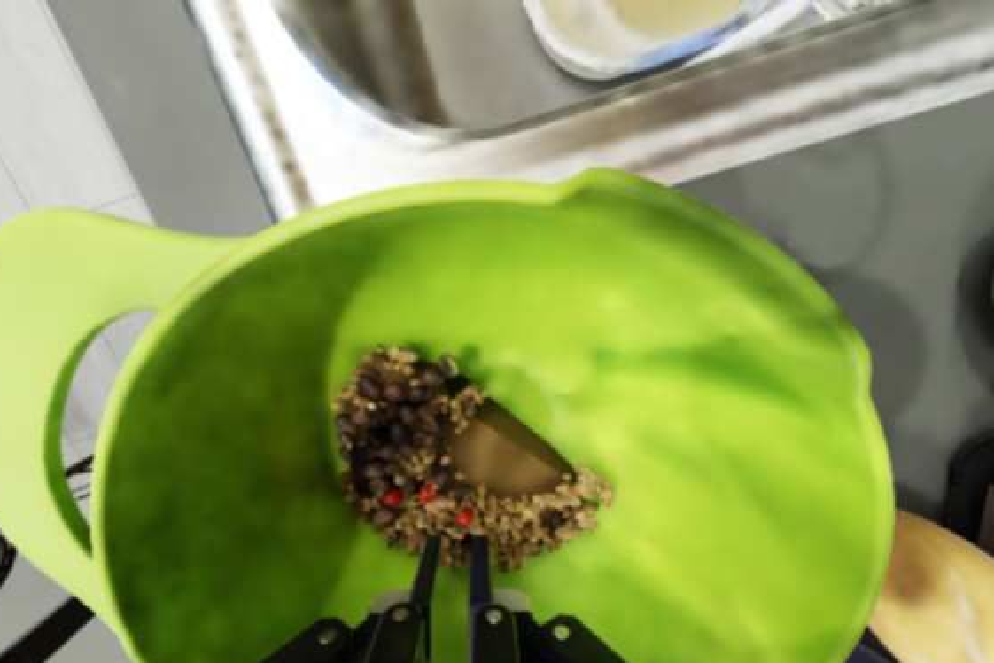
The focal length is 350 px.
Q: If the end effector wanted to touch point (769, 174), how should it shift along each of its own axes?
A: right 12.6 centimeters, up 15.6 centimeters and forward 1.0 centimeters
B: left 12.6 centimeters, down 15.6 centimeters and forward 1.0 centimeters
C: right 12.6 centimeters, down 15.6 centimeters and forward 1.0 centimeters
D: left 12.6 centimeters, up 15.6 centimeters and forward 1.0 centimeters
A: A
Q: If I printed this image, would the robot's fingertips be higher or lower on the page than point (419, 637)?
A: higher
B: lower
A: A
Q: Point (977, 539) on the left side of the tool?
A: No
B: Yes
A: A
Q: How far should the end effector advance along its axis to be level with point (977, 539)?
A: 2.3 centimeters.
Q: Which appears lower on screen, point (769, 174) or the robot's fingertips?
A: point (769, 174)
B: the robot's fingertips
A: B
